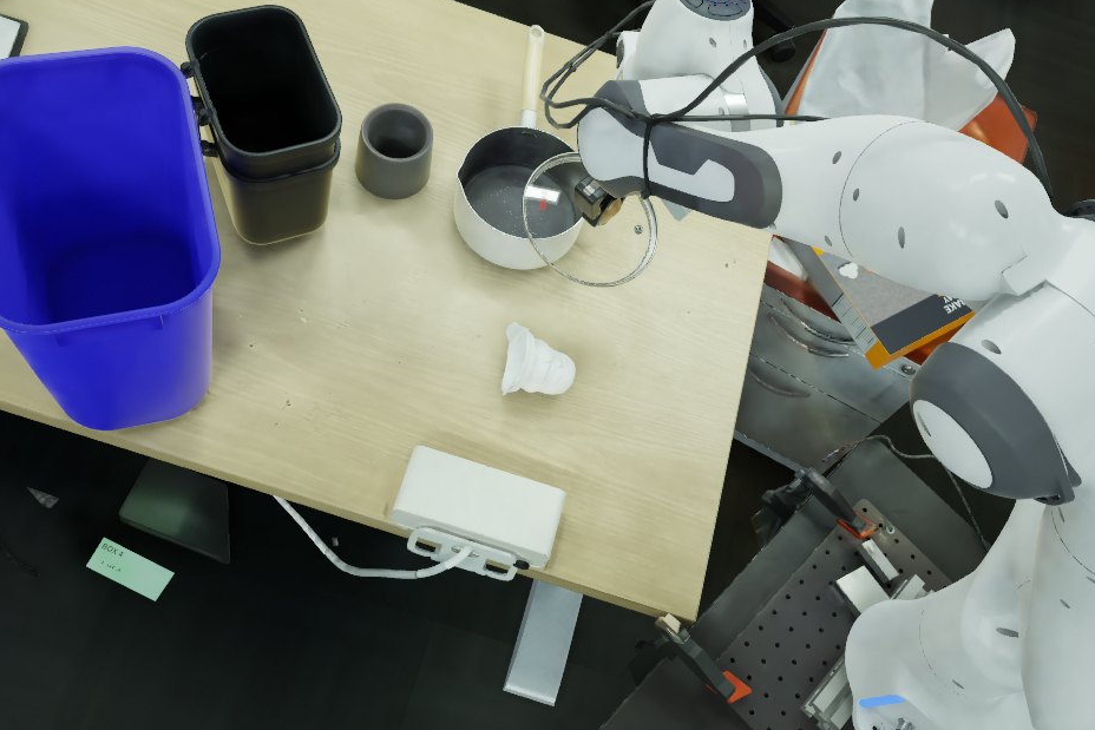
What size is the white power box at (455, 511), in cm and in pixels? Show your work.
True size ~ 17.0 cm
Edges: (398, 493), (553, 542)
Apparent size = sqrt((553 - 398)**2 + (542 - 493)**2) = 163 px
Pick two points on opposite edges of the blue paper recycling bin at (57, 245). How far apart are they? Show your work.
True size ~ 38.6 cm
Edges: (97, 48), (97, 430)
Apparent size = 430 - 48 = 382 px
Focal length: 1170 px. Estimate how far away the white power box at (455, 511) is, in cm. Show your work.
Distance from the camera = focal length * true size / apparent size = 1170 * 17.0 / 163 = 122.0 cm
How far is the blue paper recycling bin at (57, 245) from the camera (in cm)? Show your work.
Distance from the camera = focal length * true size / apparent size = 1170 * 38.6 / 382 = 118.2 cm
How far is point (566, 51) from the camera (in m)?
1.619
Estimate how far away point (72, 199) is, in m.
1.265
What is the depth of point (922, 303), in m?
1.714
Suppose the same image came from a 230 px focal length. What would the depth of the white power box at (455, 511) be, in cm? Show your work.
Distance from the camera = focal length * true size / apparent size = 230 * 17.0 / 163 = 24.0 cm
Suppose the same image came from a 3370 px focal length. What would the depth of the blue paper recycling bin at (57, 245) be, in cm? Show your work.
Distance from the camera = focal length * true size / apparent size = 3370 * 38.6 / 382 = 340.5 cm
